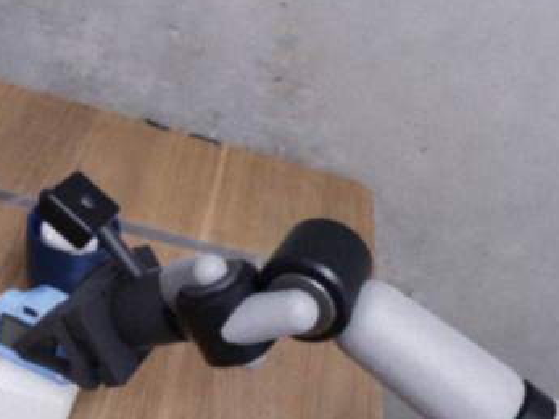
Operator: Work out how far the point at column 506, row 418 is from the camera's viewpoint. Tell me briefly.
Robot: Depth: 17.7 inches.
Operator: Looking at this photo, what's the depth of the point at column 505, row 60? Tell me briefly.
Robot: Close to 37.7 inches.
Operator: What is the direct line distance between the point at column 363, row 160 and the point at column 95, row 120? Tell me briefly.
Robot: The distance is about 14.5 inches.
